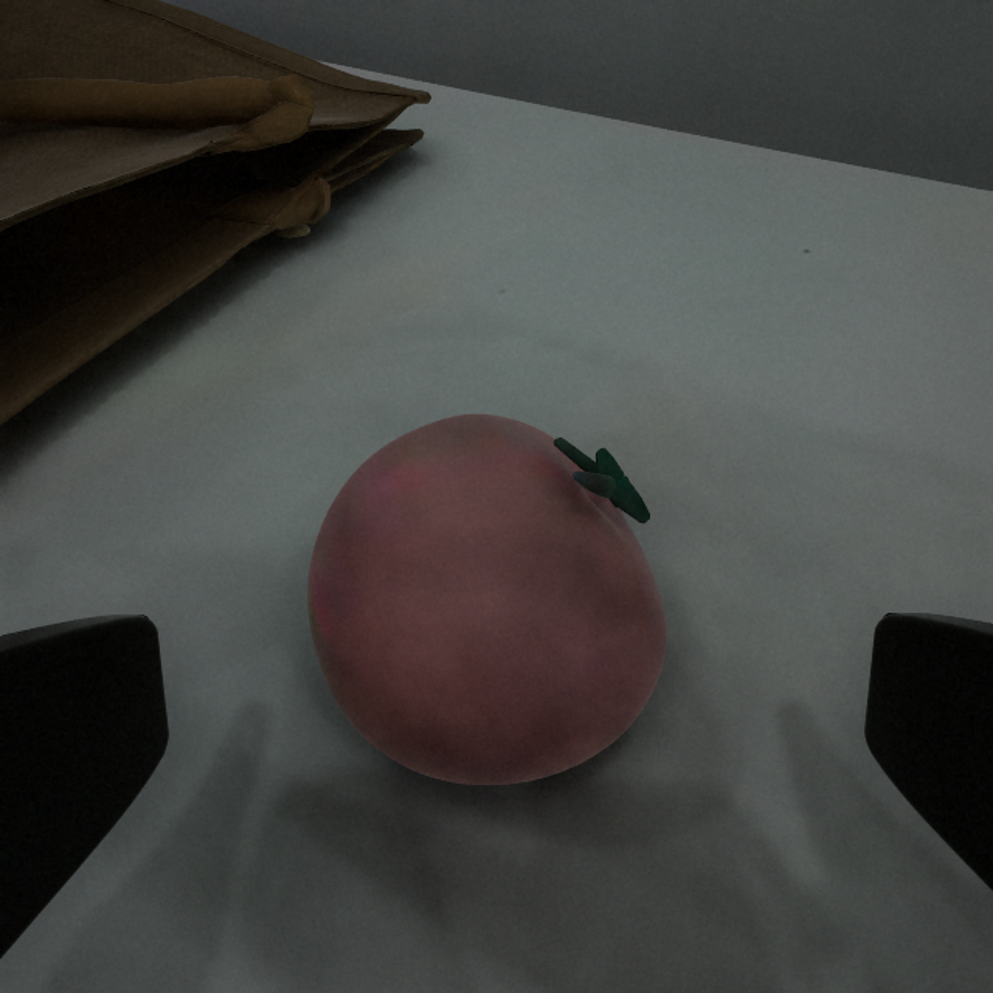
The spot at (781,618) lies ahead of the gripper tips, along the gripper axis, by four centimetres.
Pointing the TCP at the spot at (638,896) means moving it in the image down.
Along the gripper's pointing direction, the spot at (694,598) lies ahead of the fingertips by five centimetres.
